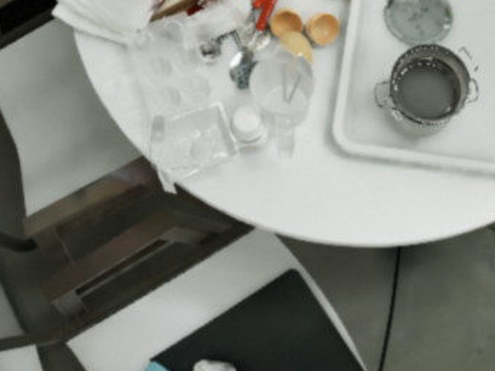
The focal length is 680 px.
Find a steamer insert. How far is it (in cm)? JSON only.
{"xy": [418, 82], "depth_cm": 83.9}
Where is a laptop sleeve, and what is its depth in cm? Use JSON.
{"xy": [315, 370], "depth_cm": 106.8}
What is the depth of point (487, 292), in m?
1.485
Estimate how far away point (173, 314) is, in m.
1.152
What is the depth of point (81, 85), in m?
1.327
